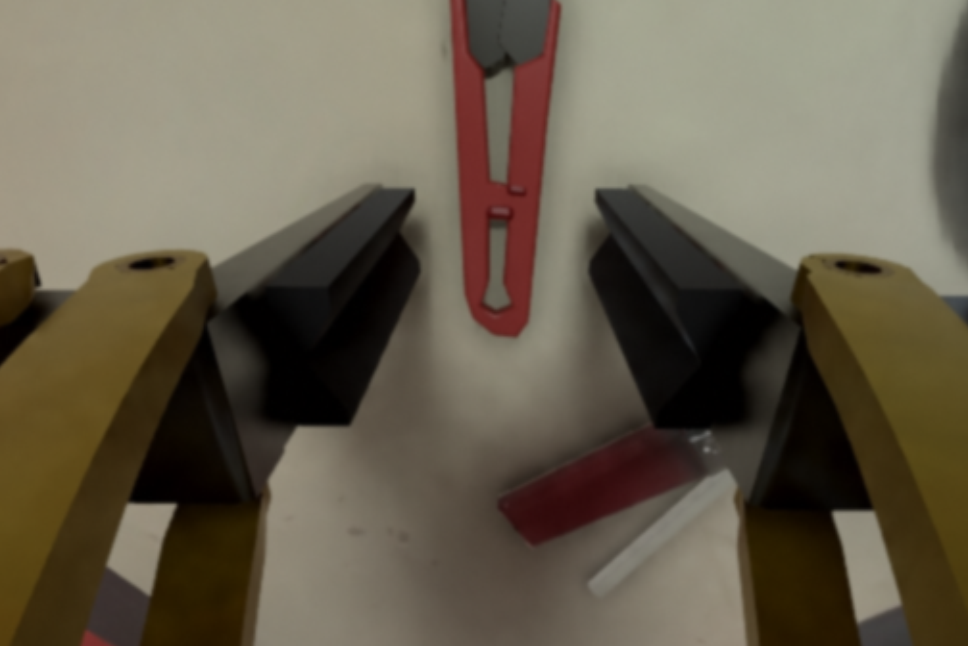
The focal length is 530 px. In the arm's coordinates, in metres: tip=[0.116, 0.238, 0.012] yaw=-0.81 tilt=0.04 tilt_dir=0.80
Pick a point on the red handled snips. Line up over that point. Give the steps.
Red handled snips: at (494, 12)
Spot straight below the gripper: (504, 221)
Error right in the picture ≈ -0.002 m
Error up in the picture ≈ 0.046 m
Picture right, in the arm's axes = (cos(yaw), sin(yaw)) = (cos(-0.81), sin(-0.81)) = (0.689, -0.724)
Picture up, in the arm's axes = (-sin(yaw), cos(yaw)) = (0.724, 0.689)
Move = error right · picture right + error up · picture up = -0.002 · (0.689, -0.724) + 0.046 · (0.724, 0.689) = (0.032, 0.033) m
Target = tip + move = (0.116, 0.238) + (0.032, 0.033) = (0.148, 0.271) m
Distance to move = √(0.032² + 0.033²) = 0.046 m
Already lined up (within 0.02 m)? 0.046 ≥ 0.02, so no
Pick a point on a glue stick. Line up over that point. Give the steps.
Glue stick: at (721, 485)
Spot straight below the gripper: (504, 221)
Error right in the picture ≈ 0.071 m
Error up in the picture ≈ -0.085 m
Picture right, in the arm's axes = (cos(yaw), sin(yaw)) = (cos(-0.81), sin(-0.81)) = (0.689, -0.724)
Picture up, in the arm's axes = (-sin(yaw), cos(yaw)) = (0.724, 0.689)
Move = error right · picture right + error up · picture up = 0.071 · (0.689, -0.724) + (-0.085) · (0.724, 0.689) = (-0.013, -0.110) m
Target = tip + move = (0.116, 0.238) + (-0.013, -0.110) = (0.103, 0.128) m
Distance to move = √((-0.013)² + (-0.110)²) = 0.111 m
Already lined up (within 0.02 m)? 0.111 ≥ 0.02, so no
